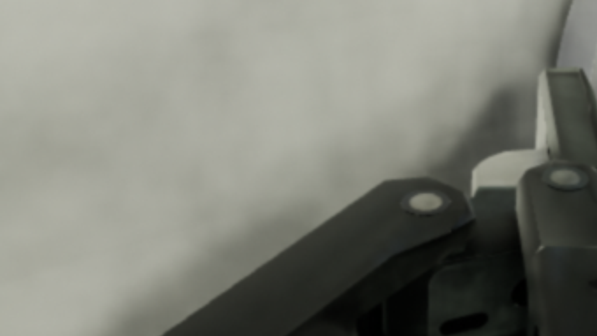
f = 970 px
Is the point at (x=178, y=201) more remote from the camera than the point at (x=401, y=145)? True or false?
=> false
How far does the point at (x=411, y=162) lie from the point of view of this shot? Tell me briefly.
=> Around 165mm.
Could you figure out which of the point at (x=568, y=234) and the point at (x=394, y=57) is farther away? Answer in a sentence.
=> That's the point at (x=394, y=57).
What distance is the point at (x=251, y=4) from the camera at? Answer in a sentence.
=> Its depth is about 134mm.
